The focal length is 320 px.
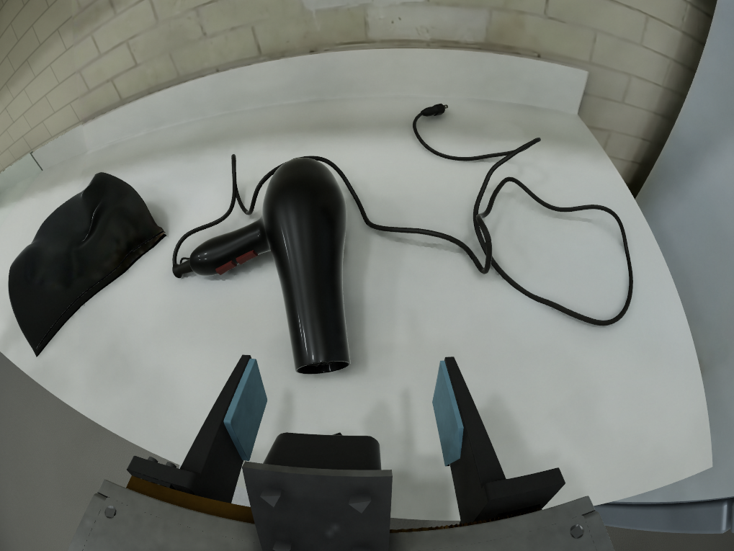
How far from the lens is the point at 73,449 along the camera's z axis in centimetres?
95.7

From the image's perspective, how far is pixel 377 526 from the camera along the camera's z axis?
48mm

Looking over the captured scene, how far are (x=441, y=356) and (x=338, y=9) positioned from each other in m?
0.56

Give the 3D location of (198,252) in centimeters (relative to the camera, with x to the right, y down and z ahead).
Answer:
(-18.0, -2.5, 30.6)

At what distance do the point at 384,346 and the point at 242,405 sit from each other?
168 mm

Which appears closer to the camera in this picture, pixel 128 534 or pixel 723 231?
pixel 128 534

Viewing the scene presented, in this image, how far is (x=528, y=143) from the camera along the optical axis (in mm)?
306

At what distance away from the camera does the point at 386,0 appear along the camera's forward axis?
0.39m

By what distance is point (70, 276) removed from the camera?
1.011ft

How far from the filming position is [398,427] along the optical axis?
228 mm

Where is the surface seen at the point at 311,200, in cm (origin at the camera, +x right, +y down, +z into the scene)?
(-4.8, -6.5, 26.7)

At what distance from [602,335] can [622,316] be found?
1.35 inches

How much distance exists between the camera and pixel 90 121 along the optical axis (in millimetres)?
588

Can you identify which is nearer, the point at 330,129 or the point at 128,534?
the point at 128,534

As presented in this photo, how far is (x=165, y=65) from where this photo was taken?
0.50 meters

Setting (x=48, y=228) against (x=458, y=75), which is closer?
(x=48, y=228)

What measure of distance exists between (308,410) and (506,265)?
234 mm
